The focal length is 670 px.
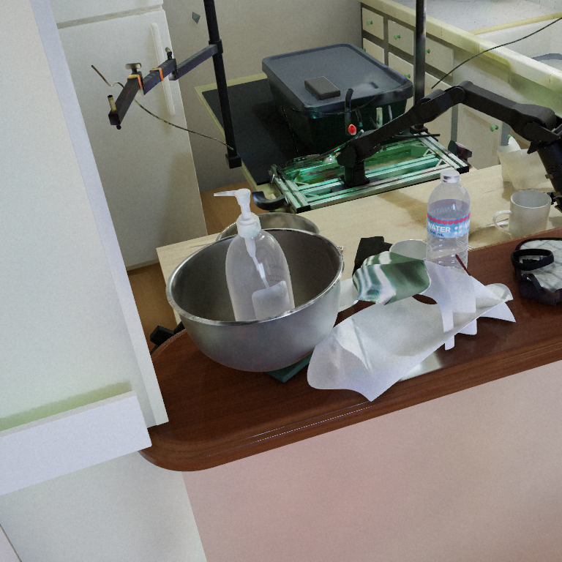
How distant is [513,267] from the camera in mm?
1135

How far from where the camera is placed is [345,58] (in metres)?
2.275

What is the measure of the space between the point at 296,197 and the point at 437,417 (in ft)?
2.927

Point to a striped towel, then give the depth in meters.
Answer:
(356,353), 0.934 meters

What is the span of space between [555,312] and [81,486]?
74.5 centimetres

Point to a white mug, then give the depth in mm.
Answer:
[525, 222], 1418 mm

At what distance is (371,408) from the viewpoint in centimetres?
92.4

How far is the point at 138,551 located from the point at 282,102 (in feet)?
5.263

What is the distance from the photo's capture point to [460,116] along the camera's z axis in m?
2.900

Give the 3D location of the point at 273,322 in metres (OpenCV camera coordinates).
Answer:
(-0.010, 0.053, 0.862)

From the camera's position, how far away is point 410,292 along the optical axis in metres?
0.959

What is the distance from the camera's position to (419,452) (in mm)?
1118

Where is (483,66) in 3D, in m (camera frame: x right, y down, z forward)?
(0.801, -0.848, 2.655)

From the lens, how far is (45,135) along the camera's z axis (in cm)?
67.1

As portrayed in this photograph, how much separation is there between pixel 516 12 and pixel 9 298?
9.257ft

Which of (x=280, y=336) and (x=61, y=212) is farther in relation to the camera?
(x=280, y=336)

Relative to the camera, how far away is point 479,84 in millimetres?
2712

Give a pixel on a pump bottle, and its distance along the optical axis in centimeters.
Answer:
[271, 279], 89.7 centimeters

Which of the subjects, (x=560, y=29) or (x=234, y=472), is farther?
(x=560, y=29)

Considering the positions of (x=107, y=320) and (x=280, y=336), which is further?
(x=280, y=336)
